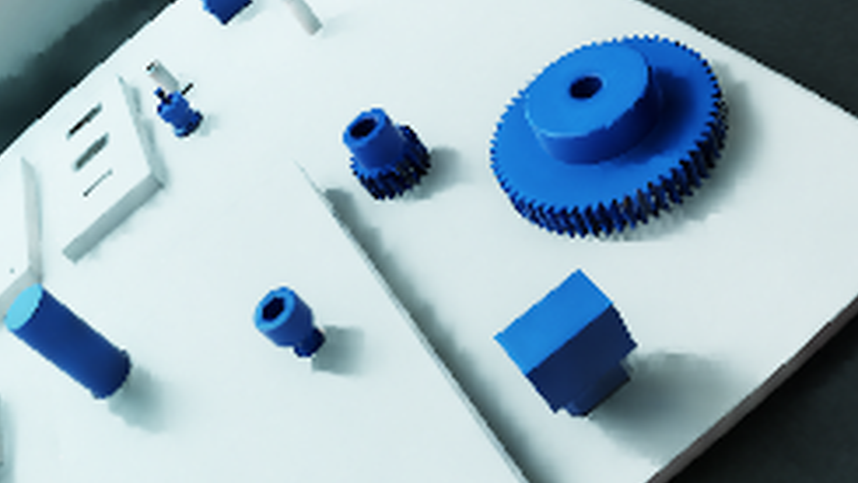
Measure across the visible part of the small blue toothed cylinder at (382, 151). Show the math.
Physical span ~ 2.6 cm
Opposite edges: (354, 117), (412, 187)
Span in the image = sqrt((412 - 354)**2 + (187 - 117)**2) = 91 px
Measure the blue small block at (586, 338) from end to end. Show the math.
Physical span ~ 2.1 cm
Opposite edges: (530, 384), (619, 312)
Span in the image = sqrt((619 - 530)**2 + (384 - 312)**2) = 114 px
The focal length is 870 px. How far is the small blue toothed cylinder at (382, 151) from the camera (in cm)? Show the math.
Distance from the camera = focal length * physical span / span in the image = 870 * 2.6 / 91 = 24.9 cm
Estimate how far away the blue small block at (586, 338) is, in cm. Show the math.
Distance from the camera = focal length * physical span / span in the image = 870 * 2.1 / 114 = 16.0 cm
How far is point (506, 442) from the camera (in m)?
0.180
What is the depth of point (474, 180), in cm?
23.7
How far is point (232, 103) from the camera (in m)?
0.340
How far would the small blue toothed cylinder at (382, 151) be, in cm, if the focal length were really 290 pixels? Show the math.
Distance from the camera = focal length * physical span / span in the image = 290 * 2.6 / 91 = 8.3 cm
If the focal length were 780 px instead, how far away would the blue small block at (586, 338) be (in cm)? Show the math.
Distance from the camera = focal length * physical span / span in the image = 780 * 2.1 / 114 = 14.4 cm
